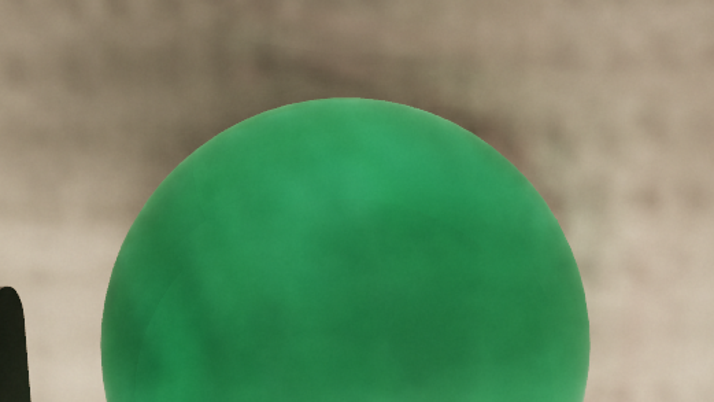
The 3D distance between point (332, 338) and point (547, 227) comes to 31 mm.
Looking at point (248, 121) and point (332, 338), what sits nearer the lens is point (332, 338).
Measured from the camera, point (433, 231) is 89 mm away.
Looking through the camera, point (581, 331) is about 101 mm away.
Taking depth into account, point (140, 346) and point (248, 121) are 30 mm apart.
